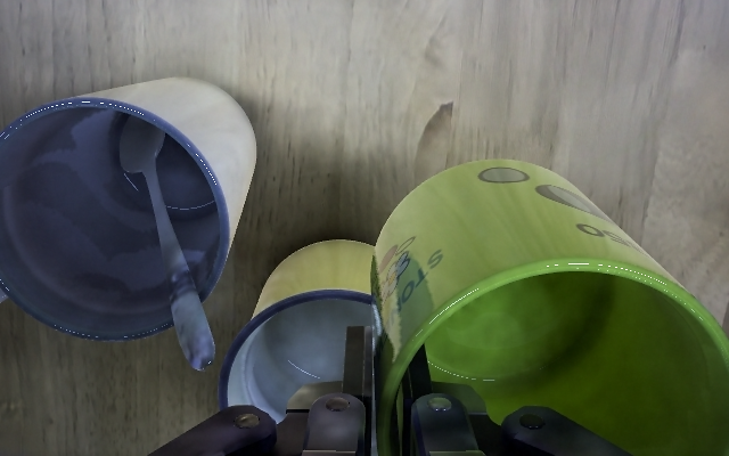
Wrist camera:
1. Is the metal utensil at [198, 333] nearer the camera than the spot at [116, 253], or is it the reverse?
the metal utensil at [198, 333]
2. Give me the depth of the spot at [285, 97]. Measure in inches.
14 inches
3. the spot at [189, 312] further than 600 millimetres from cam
no
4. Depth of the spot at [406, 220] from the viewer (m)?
0.24 metres
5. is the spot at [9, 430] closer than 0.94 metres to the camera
yes
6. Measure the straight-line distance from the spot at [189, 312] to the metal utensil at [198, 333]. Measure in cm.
1 centimetre
